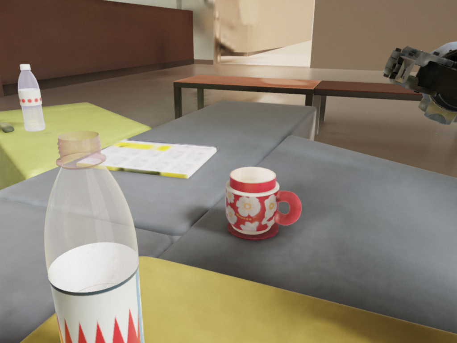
deeper object, the clear water bottle near (105, 297) vs the clear bottle near (32, 118): the clear bottle
the clear bottle near (32, 118) len: 20.0 cm
